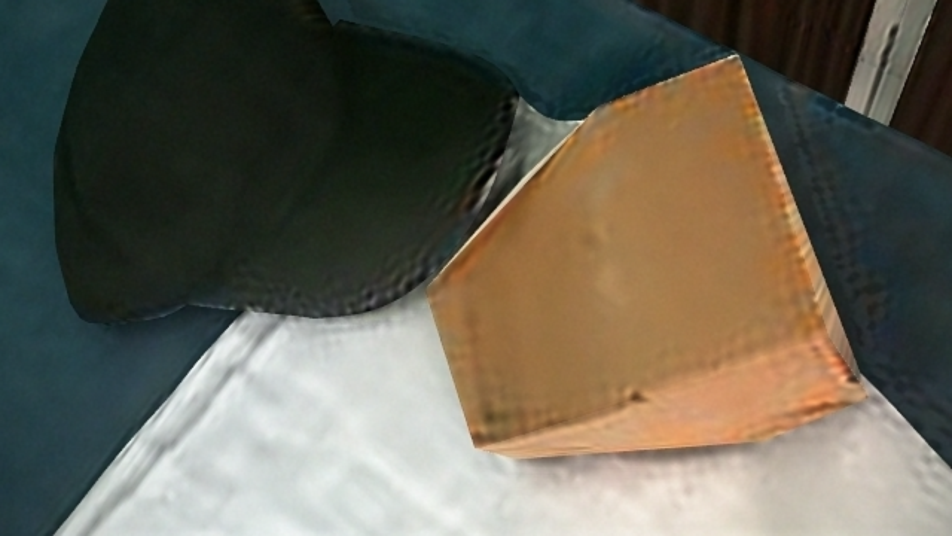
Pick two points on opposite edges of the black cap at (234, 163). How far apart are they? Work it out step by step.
True span: about 19.9 cm
Edge pixels: (53, 163), (501, 163)
Span in pixels = 501 - 53 = 448 px
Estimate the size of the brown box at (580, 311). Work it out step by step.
True span: about 13.8 cm
Edge pixels: (447, 362), (804, 226)
Span in pixels = sqrt((804 - 447)^2 + (362 - 226)^2) = 382 px
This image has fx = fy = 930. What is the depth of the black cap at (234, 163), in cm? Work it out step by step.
Distance from the camera = focal length * true span / span in pixels = 930 * 19.9 / 448 = 41.3 cm
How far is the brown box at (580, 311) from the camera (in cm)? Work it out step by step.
Distance from the camera = focal length * true span / span in pixels = 930 * 13.8 / 382 = 33.6 cm
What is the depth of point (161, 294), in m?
0.416
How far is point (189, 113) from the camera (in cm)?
40.3
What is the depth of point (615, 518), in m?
0.360
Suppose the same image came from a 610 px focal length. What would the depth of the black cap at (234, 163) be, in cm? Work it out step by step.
Distance from the camera = focal length * true span / span in pixels = 610 * 19.9 / 448 = 27.1 cm
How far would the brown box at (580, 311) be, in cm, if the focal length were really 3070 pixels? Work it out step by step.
Distance from the camera = focal length * true span / span in pixels = 3070 * 13.8 / 382 = 110.9 cm
